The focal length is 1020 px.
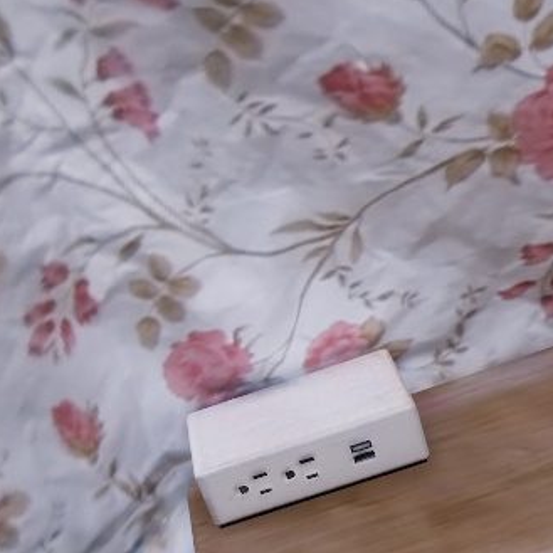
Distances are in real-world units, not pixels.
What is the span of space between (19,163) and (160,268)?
0.108 metres

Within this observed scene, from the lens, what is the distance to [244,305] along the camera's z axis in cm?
64.2

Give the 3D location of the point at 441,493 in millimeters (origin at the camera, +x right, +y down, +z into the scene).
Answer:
(98, 129, 611)

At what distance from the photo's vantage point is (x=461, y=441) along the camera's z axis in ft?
2.119

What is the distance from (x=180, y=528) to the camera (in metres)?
0.702

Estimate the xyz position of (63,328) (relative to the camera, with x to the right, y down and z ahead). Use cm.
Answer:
(-12.9, 3.1, 60.6)

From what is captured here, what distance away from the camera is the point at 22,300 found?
22.91 inches

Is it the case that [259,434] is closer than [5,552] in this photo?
No

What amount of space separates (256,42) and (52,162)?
13.3 centimetres

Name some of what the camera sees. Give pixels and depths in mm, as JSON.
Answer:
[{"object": "white box", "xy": [331, 407], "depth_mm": 635}]

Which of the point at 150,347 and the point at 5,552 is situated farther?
the point at 150,347

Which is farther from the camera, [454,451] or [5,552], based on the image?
[454,451]

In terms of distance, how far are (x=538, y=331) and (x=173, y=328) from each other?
0.808ft

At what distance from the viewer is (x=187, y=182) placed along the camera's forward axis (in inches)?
23.62

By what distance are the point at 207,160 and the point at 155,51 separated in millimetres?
74

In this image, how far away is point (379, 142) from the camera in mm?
574

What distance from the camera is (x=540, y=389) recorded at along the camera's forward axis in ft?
2.191

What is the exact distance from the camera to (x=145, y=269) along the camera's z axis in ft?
2.022
